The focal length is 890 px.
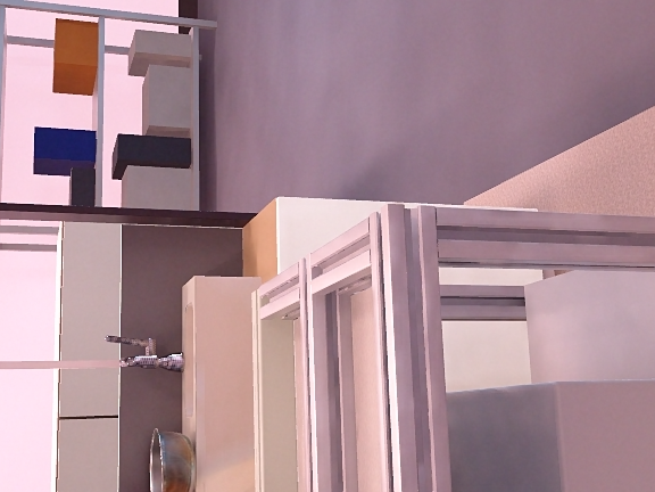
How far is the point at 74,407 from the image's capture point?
6.040ft

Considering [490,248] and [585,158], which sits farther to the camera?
[585,158]

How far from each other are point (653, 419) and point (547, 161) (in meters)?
0.697

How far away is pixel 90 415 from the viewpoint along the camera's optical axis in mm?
1848

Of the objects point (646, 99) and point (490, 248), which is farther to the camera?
point (646, 99)

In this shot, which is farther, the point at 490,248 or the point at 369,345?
the point at 369,345

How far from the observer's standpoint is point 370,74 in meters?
2.182

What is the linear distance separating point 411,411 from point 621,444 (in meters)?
0.238

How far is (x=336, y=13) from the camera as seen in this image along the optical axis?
244.9cm

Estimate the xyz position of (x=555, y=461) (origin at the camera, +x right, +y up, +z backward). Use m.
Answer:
(0.193, -0.182, -0.751)

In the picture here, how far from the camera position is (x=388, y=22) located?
2.077m

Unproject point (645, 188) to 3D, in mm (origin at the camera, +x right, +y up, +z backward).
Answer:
(423, 76, -1180)

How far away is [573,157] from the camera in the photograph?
134.0cm

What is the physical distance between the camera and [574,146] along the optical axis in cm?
133.9

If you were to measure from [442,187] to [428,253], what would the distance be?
44.40 inches

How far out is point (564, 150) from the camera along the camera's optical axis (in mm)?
1365

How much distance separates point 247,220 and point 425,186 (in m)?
0.562

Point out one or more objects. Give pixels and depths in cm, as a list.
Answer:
- silver metal bowl (176, 473): 122.1 cm
